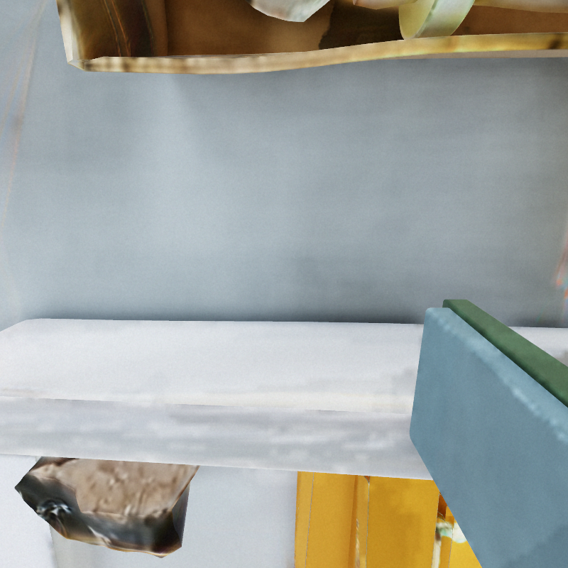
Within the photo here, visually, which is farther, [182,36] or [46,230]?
[46,230]

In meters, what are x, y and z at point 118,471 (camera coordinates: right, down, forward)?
(-0.059, 0.066, 0.154)

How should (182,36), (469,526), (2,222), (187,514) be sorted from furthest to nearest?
1. (187,514)
2. (2,222)
3. (182,36)
4. (469,526)

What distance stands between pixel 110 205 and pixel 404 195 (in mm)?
118

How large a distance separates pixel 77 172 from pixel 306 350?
11.5cm

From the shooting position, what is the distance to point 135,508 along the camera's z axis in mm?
147

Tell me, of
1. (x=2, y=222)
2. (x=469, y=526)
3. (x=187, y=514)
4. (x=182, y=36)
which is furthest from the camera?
(x=187, y=514)

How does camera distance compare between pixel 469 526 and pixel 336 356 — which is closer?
pixel 469 526

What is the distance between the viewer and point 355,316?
19.3 centimetres

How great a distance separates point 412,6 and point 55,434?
0.127 meters

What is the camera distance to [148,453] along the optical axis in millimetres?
102

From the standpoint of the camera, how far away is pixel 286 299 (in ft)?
0.625

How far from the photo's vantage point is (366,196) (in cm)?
17.5

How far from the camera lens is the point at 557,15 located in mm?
151

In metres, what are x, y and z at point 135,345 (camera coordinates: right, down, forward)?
(-0.057, 0.023, 0.165)

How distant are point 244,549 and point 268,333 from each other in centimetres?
13.6

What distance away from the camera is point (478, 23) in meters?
0.152

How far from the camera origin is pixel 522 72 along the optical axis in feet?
0.527

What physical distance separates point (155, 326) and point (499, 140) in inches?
5.94

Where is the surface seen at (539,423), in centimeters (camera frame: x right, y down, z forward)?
(2.3, 1.3, 4.3)

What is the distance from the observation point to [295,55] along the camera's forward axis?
0.089m

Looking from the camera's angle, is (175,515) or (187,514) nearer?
(175,515)
